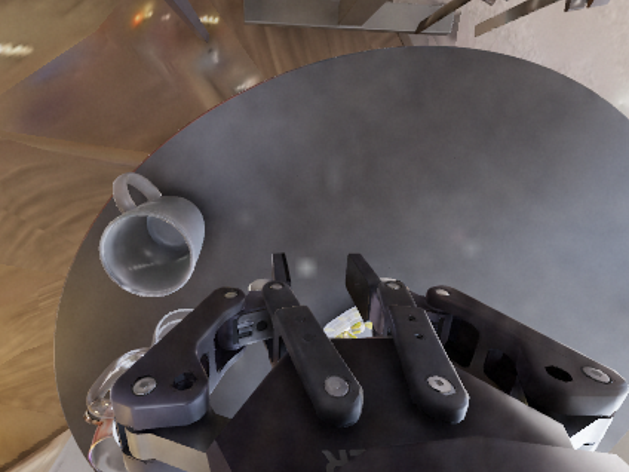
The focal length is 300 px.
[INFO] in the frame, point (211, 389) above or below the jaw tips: below
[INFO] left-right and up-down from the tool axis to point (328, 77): right 5 cm, up 13 cm
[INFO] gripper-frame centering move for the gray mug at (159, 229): left 16 cm, down 4 cm
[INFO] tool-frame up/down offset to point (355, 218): down 4 cm
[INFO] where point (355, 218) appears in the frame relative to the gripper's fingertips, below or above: above
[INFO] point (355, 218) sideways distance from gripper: right 9 cm
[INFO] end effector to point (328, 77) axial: 22 cm
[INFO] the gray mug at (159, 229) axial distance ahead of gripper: 22 cm
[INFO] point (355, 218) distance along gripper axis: 23 cm
